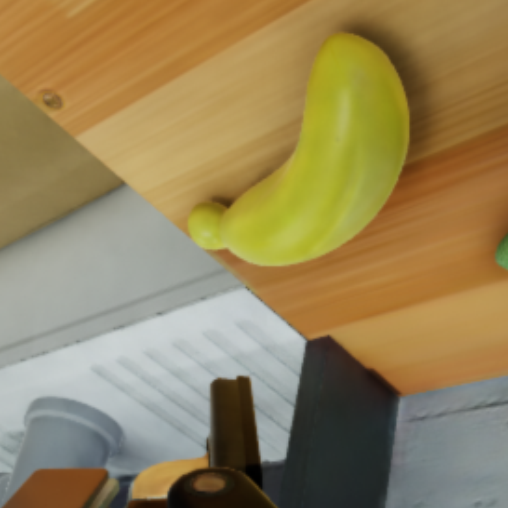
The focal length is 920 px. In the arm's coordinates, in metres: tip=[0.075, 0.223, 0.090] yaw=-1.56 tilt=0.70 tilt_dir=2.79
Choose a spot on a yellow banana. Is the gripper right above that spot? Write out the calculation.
Yellow banana: pixel (257, 229)
Going straight down, the gripper lands at: (445, 46)
Error right in the image ≈ -0.041 m
Error up in the image ≈ -0.050 m
Image right, in the arm's axes = (cos(yaw), sin(yaw)) = (cos(-1.56), sin(-1.56)) = (0.011, -1.000)
Image up, in the arm's axes = (-sin(yaw), cos(yaw)) = (1.000, 0.011)
Move = error right × image right + error up × image up = -0.041 × (0.011, -1.000) + (-0.050) × (1.000, 0.011) = (-0.050, 0.040) m
Target = tip + move = (0.075, 0.223) + (-0.050, 0.040) = (0.025, 0.263) m
Distance to move = √((-0.050)² + 0.040²) = 0.064 m
Lined up (within 0.02 m)? 0.064 ≥ 0.02, so no
